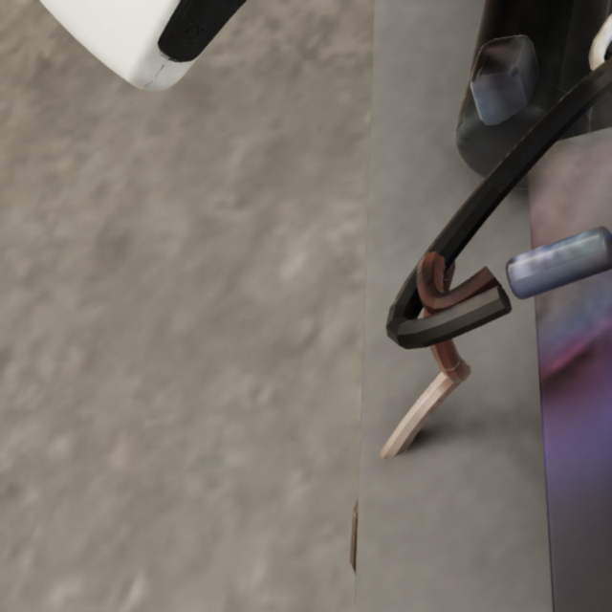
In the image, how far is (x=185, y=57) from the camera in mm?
566

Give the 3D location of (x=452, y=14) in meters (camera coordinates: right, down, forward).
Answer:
(0.050, -0.099, 0.760)

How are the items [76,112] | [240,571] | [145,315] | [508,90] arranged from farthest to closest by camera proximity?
[76,112], [145,315], [240,571], [508,90]

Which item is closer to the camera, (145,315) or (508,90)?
(508,90)

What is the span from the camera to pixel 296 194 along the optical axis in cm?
202.3

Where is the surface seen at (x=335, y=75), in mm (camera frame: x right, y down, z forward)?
(27, -216, 2091)

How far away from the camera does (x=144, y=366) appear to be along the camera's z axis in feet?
6.48

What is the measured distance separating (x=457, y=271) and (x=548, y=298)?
0.14m

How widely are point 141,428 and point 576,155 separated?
1386 millimetres

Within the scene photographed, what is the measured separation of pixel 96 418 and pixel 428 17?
1.24 meters

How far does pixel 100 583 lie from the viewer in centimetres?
185.6

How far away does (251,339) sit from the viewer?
1944 mm

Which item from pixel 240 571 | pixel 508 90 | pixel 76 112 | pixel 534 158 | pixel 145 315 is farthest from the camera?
pixel 76 112

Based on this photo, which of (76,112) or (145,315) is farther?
(76,112)

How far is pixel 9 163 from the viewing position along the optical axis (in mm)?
2199

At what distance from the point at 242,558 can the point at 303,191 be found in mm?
375

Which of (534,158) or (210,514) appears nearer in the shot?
(534,158)

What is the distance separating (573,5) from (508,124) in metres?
0.05

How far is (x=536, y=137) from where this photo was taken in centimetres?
55.8

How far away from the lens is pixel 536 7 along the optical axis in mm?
686

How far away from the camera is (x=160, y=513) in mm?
1874

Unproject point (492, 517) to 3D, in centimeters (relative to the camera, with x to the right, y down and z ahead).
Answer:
(5.3, 6.0, 63.2)

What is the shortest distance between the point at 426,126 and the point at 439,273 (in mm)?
203
